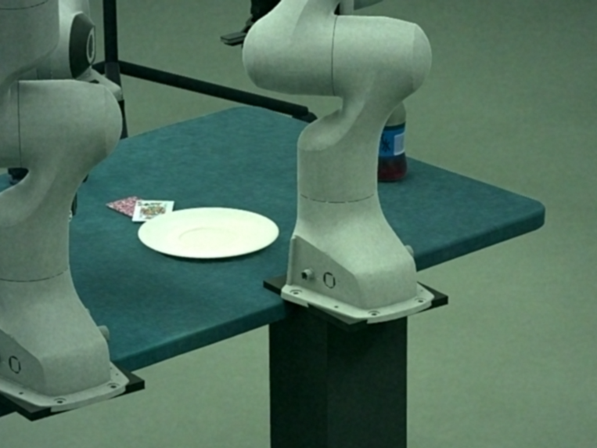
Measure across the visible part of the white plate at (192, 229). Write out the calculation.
True span: about 20.4 cm
Edge pixels: (138, 232), (278, 232)
Span in the image = 278 - 138 = 140 px
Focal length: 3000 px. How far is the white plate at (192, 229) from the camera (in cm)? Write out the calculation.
Distance from the camera = focal length * true span / span in the image = 3000 * 20.4 / 140 = 437.1 cm
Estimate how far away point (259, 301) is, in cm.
416.5
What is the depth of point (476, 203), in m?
4.53
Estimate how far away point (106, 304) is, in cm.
415.6
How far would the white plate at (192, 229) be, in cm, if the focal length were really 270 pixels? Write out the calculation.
Distance from the camera = focal length * true span / span in the image = 270 * 20.4 / 140 = 39.3 cm
